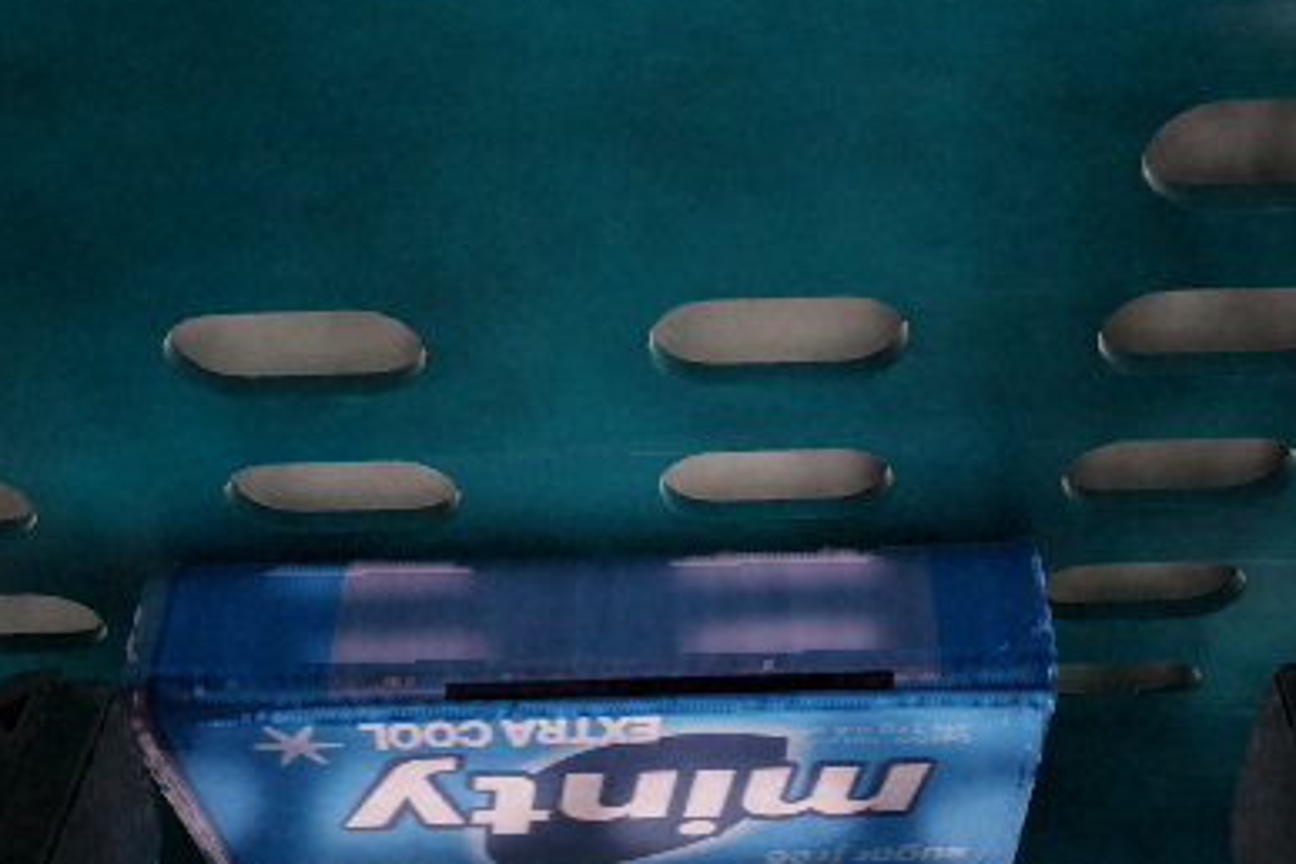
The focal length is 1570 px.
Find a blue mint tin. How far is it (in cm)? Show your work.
Pixel: (761, 741)
Edges: (134, 732), (1054, 703)
Apparent size = sqrt((1054 - 134)**2 + (732 - 703)**2) = 920 px
Real size ~ 7.7 cm
Depth = focal length * real size / apparent size = 1570 * 7.7 / 920 = 13.1 cm
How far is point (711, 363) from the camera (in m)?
0.128
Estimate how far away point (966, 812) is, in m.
0.147
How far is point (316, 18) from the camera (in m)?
0.098
